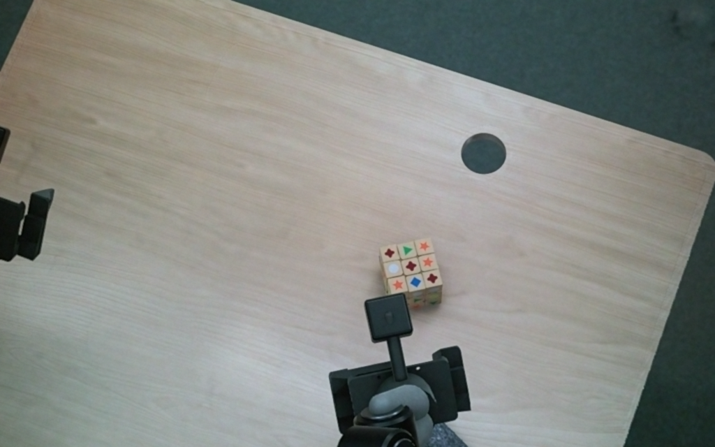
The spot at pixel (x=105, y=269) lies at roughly 2.7 m from the camera.
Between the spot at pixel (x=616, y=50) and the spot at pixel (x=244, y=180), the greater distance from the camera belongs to the spot at pixel (x=616, y=50).
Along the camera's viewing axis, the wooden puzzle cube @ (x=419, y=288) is 2.7 m out.
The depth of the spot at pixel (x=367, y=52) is 2.8 m.
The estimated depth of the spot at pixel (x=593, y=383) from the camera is 2.7 m.
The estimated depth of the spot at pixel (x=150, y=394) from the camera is 2.7 m.
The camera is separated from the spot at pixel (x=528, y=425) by 2.7 m.
